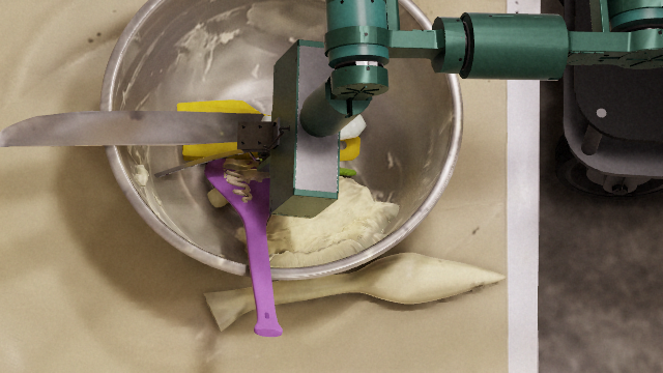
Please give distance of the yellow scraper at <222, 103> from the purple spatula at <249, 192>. About 0.12m apart.
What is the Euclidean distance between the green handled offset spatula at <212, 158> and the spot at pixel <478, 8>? They're about 0.34m apart.
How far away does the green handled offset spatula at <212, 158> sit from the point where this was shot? About 2.52m.
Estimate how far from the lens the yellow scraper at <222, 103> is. It's 2.56m away.
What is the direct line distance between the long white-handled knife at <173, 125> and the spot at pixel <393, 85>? I get 0.24m.
